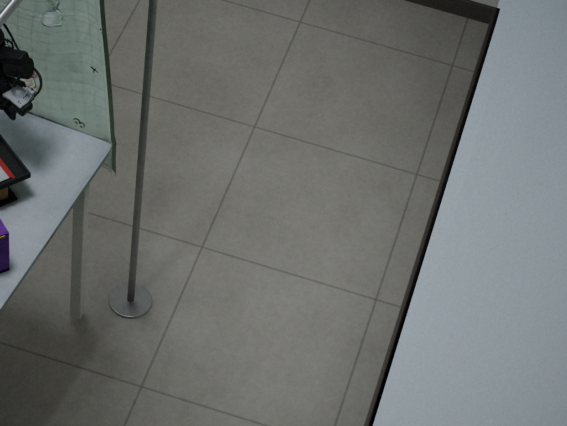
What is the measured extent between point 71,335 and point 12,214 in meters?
0.774

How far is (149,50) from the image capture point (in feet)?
14.236

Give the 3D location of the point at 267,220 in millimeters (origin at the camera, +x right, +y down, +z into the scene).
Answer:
(-55, 25, 5464)

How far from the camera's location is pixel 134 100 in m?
5.765

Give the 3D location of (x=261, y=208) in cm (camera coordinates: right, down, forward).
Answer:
(-7.4, -1.4, 549.6)

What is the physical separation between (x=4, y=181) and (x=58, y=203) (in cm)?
17.8

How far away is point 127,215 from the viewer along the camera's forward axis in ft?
17.735

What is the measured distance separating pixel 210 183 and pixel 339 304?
0.653m

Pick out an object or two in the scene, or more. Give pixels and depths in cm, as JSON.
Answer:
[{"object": "black tray", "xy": [19, 171], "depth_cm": 435.0}]

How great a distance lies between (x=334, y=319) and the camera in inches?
205.47

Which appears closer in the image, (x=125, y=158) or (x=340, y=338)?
(x=340, y=338)

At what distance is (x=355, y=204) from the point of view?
5559 millimetres

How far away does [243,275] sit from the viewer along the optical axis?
529.3cm

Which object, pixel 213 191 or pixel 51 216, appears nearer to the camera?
pixel 51 216

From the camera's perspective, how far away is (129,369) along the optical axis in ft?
16.387

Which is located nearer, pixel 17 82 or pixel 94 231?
pixel 17 82

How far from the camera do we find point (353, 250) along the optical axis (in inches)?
213.45

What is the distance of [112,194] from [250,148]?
535 mm
